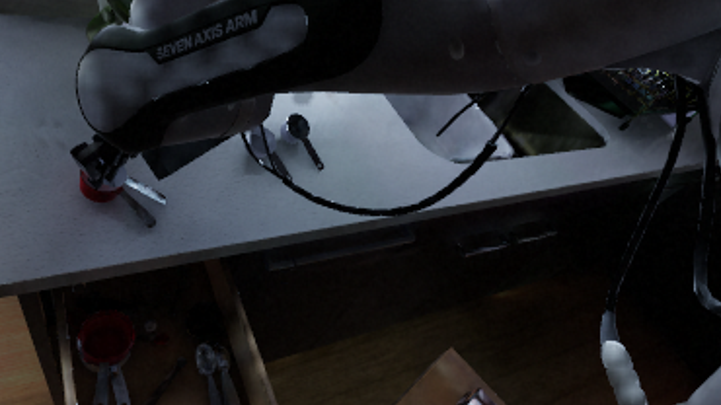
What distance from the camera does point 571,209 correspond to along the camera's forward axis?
1436 millimetres

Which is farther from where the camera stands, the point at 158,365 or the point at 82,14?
the point at 82,14

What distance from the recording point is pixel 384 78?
0.260 m

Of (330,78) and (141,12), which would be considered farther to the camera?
(141,12)

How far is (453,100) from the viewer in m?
1.371

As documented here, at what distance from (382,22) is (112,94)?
0.197 metres

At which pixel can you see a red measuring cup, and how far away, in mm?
(110, 345), 632 mm

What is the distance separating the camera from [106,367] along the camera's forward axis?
57.8cm

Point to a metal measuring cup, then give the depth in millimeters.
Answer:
(297,131), 892 millimeters

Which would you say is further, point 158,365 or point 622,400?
point 158,365

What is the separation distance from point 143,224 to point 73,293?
0.624ft

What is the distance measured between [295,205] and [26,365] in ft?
3.497

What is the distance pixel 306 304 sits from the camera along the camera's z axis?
110.8 centimetres

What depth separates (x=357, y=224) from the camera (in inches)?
32.45

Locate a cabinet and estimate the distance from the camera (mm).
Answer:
[427,275], 1362 mm

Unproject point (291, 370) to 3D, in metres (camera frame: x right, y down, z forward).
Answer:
(-0.257, 0.577, 1.528)

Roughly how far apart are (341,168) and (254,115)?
488 millimetres

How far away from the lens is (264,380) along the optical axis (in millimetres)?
635

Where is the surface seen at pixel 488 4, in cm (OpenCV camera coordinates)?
(5.6, -9.4, 23.0)

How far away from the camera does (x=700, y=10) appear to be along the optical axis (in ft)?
0.713
